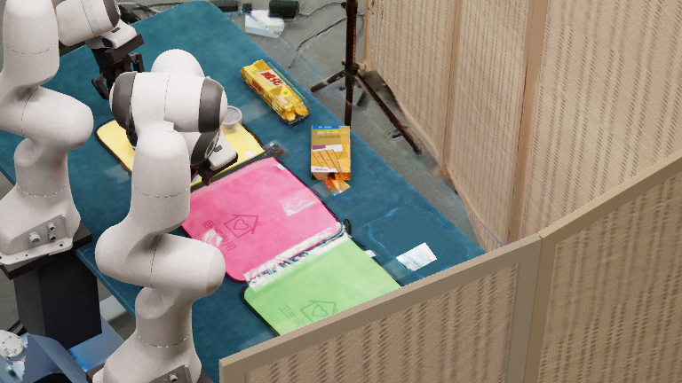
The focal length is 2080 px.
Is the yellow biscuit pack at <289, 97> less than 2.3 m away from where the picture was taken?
nope

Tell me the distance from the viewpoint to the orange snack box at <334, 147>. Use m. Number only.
4.72

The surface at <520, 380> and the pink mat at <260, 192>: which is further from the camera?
pink mat at <260, 192>

